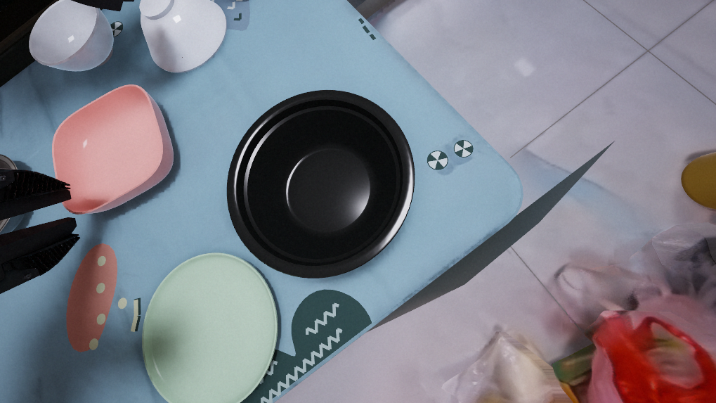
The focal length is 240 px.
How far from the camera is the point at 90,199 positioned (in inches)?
10.78

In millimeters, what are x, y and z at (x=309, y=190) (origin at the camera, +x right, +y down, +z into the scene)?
(-49, -12, 242)

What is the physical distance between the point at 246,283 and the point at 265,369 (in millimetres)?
77

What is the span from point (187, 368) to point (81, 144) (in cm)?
29.5

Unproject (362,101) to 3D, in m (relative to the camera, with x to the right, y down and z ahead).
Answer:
(0.004, -0.085, 0.203)

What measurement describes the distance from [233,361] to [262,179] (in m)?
0.17

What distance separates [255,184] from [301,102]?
8.6cm

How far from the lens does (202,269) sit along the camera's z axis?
242 mm

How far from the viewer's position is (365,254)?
7.03 inches

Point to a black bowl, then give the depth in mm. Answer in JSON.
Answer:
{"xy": [295, 212], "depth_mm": 239}

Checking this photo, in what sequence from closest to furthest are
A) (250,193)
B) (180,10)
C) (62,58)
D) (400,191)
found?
1. (400,191)
2. (250,193)
3. (180,10)
4. (62,58)

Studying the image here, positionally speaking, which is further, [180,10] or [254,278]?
[180,10]

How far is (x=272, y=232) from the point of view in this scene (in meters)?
0.21

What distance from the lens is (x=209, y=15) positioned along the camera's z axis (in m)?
0.29

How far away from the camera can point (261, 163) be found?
0.740ft

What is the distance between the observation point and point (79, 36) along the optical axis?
324 millimetres

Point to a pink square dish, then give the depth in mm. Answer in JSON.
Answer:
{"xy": [112, 127], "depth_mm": 296}

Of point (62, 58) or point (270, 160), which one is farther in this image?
point (62, 58)

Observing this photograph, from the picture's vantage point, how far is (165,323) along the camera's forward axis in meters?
0.24

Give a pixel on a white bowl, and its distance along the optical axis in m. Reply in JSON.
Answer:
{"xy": [186, 47], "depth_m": 0.282}

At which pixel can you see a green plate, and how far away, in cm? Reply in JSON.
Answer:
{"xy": [201, 352], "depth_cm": 22.7}
